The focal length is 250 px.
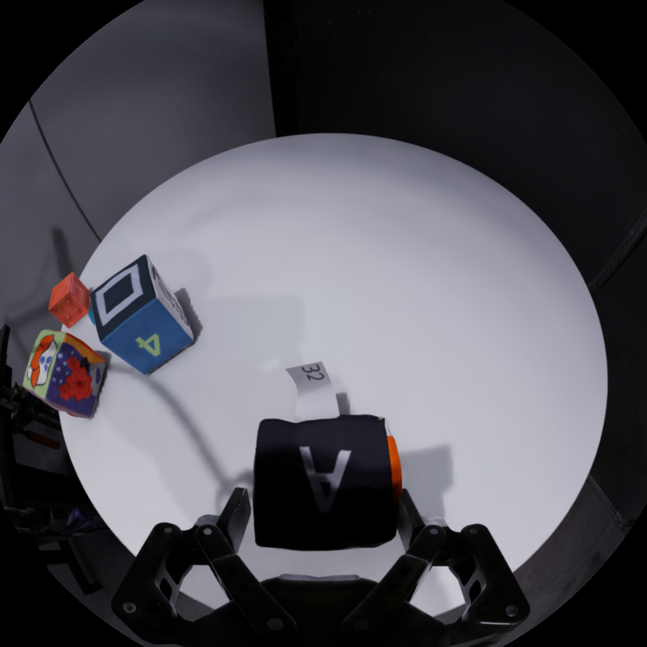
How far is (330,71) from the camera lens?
0.68 metres

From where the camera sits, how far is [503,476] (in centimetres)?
16.7

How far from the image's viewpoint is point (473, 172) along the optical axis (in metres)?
0.50

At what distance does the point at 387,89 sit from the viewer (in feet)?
1.95

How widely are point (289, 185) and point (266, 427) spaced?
430 millimetres

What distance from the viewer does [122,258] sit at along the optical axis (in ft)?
1.11

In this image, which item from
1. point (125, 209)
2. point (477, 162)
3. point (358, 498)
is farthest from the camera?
point (125, 209)

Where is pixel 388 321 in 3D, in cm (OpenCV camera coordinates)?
(6.8, -0.2, 26.1)

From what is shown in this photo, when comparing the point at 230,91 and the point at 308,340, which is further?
the point at 230,91

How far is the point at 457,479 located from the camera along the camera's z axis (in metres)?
0.17

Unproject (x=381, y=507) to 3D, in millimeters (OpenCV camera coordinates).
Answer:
(30, 96, 107)

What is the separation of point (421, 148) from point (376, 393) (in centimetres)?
70.8

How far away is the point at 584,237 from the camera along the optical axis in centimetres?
40.1

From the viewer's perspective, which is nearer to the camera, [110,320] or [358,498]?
[358,498]

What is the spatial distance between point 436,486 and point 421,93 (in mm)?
954

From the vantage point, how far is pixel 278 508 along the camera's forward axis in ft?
0.35

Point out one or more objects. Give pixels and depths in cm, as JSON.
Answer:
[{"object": "small red-orange cube toy", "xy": [68, 309], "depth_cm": 24.8}]

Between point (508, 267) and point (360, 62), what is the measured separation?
90.5 cm
